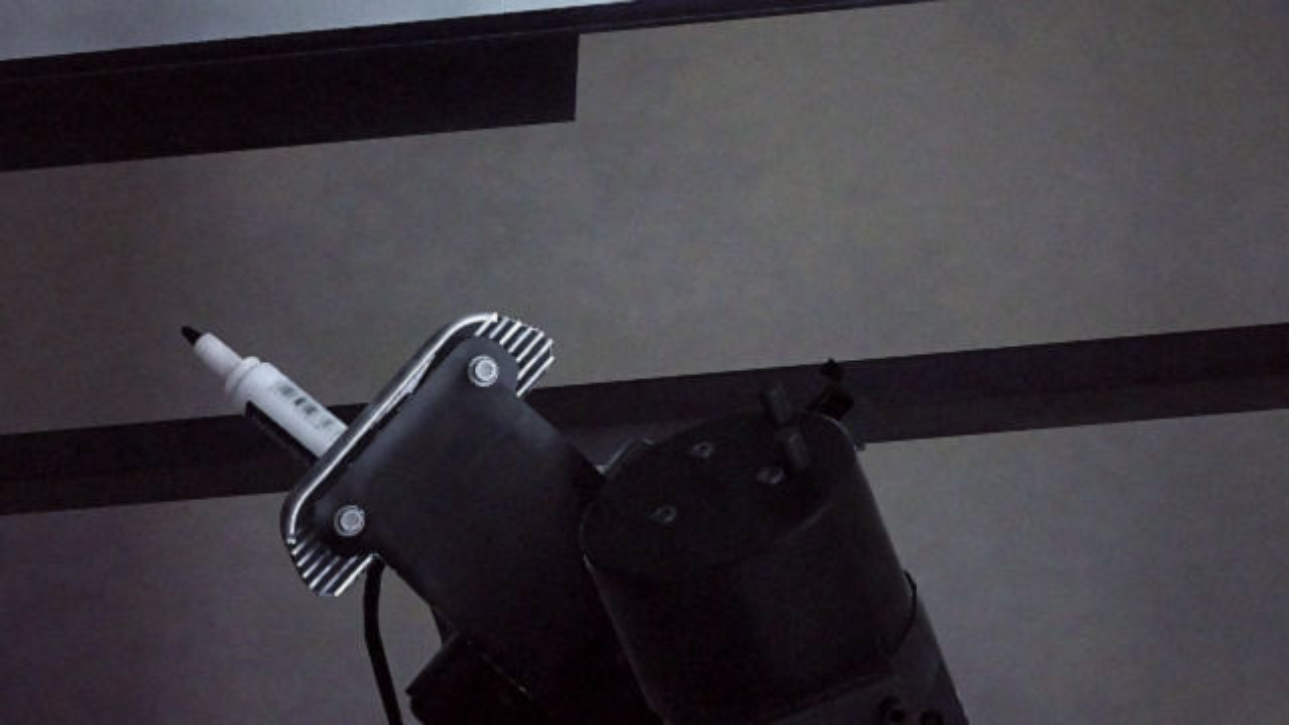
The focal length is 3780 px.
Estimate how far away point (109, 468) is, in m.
1.512
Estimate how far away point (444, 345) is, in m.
0.864
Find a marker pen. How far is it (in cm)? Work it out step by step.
Location: (297, 411)
Endpoints: (237, 410), (273, 367)
Size in pixels = sqrt((273 - 237)**2 + (410 - 367)**2) = 56 px
Real size ~ 1.5 cm
Depth = focal length * real size / size in pixels = 3780 * 1.5 / 56 = 101.2 cm
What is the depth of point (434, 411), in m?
0.858
